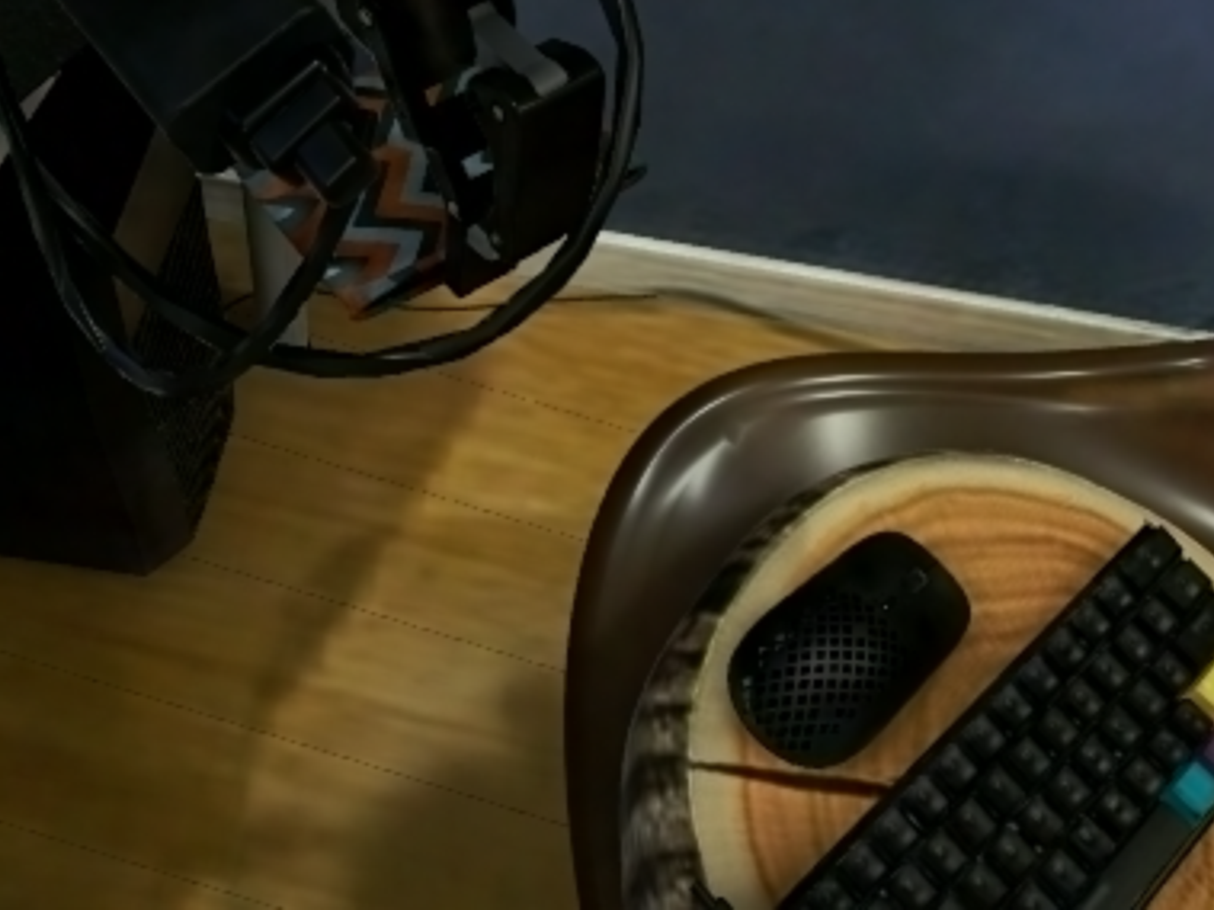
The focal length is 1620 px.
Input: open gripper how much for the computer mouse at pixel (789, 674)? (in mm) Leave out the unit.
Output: 66
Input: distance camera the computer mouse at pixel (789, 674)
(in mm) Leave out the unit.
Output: 666
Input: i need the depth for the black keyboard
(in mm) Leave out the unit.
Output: 680
